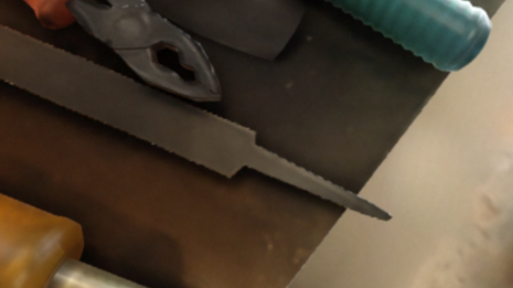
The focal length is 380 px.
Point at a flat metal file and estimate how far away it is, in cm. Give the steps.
Pixel: (97, 94)
Opposite edges: (181, 156), (201, 109)
Span in the image = sqrt((201 - 181)^2 + (156 - 109)^2) = 51 px
Actual span ≈ 2.4 cm
Depth = focal length * actual span / span in the image = 380 * 2.4 / 51 = 17.9 cm
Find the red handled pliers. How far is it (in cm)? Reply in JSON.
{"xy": [123, 30], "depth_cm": 18.1}
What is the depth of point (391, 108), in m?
0.199
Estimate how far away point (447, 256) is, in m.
0.912
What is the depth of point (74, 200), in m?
0.180
